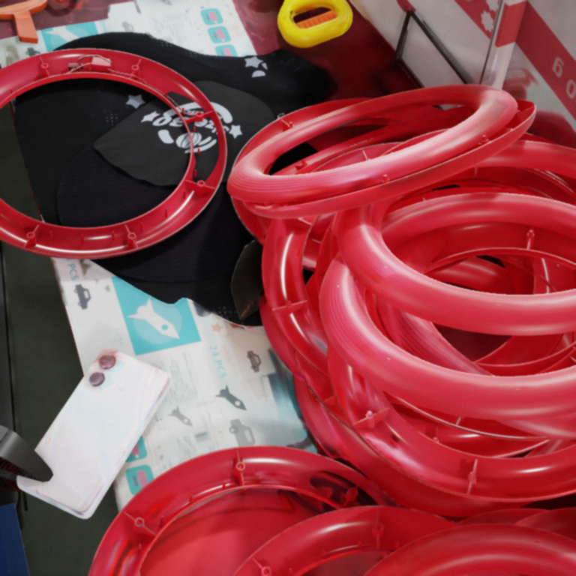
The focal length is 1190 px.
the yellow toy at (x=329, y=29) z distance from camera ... 4.7ft
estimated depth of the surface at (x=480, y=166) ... 3.8ft
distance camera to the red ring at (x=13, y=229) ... 4.1ft
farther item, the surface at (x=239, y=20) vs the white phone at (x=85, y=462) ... the surface at (x=239, y=20)
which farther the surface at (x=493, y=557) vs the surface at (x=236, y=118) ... the surface at (x=236, y=118)
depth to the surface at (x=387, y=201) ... 3.7ft
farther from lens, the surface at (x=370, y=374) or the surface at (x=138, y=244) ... the surface at (x=138, y=244)
